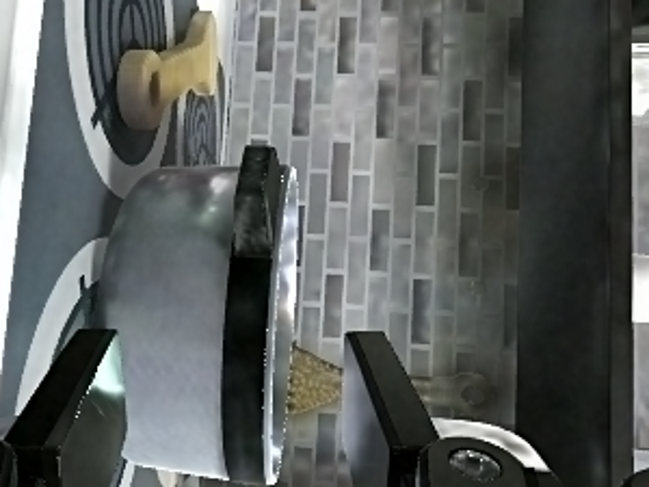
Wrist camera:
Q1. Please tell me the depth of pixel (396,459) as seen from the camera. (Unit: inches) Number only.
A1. 2.9

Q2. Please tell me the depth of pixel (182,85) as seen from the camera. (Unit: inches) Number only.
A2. 9.7

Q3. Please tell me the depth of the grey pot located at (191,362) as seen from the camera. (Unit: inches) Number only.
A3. 7.0

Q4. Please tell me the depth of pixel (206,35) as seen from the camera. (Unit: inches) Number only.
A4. 11.4

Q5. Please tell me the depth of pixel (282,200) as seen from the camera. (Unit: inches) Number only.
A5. 7.8

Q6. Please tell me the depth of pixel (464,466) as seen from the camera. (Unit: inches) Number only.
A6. 2.6

